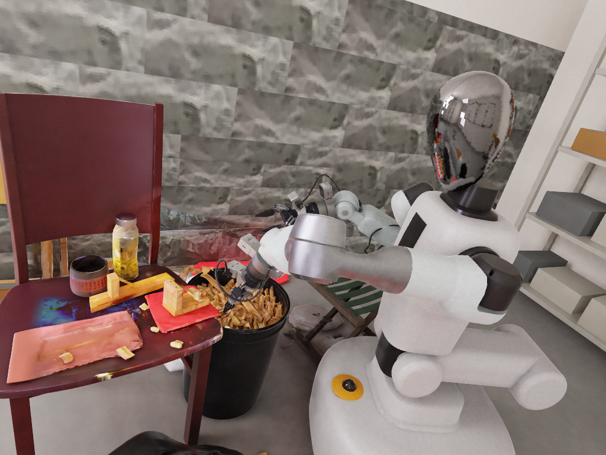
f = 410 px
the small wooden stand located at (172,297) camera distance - 103.3cm
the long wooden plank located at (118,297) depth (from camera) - 105.7cm
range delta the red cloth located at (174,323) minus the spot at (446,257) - 26.8cm
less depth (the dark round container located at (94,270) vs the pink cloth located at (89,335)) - The pink cloth
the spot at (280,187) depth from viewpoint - 205.9cm
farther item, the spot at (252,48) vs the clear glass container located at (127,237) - The spot at (252,48)
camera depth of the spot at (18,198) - 98.6cm
